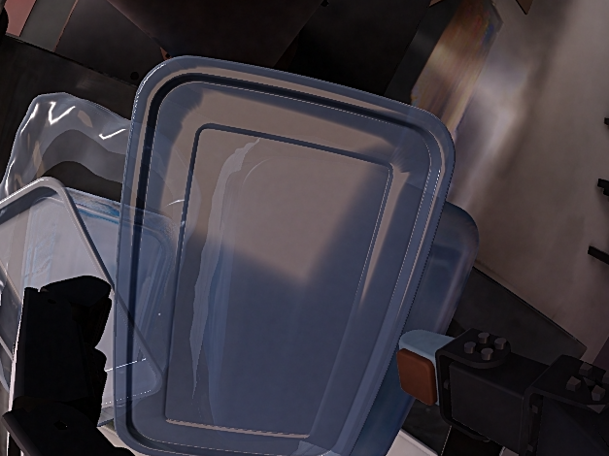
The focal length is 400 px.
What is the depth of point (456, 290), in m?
0.172
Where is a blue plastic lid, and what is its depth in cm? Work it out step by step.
Pixel: (305, 250)
Endpoints: (116, 246), (415, 296)
Size in pixels = √((415 − 116)² + (296 − 246)²) = 303 px
Physical size ≈ 10.2 cm
Distance = focal length × physical size ÷ size in pixels = 400 × 10.2 ÷ 303 = 13.5 cm
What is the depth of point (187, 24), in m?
0.154
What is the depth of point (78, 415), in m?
0.062
